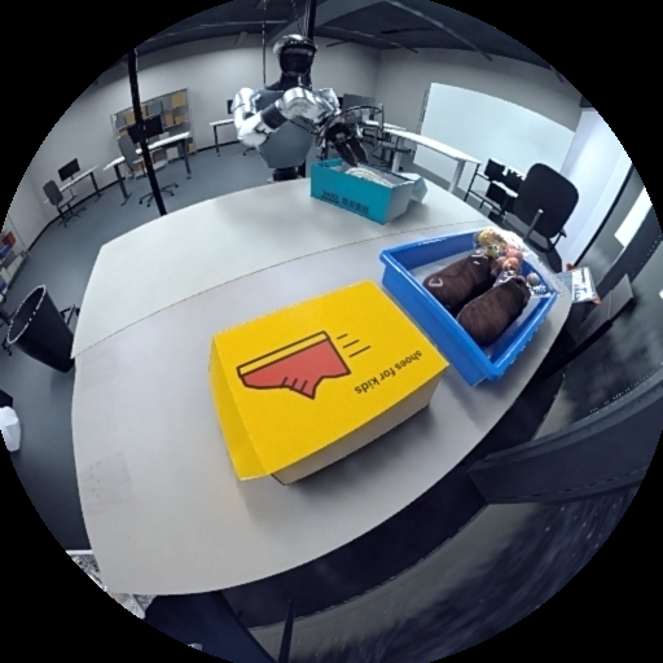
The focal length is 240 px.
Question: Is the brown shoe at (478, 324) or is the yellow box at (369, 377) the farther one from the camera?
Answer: the brown shoe

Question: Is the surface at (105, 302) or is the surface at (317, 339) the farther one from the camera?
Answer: the surface at (105, 302)

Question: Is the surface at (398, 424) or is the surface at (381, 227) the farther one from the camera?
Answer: the surface at (381, 227)

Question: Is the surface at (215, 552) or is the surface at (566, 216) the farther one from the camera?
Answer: the surface at (566, 216)

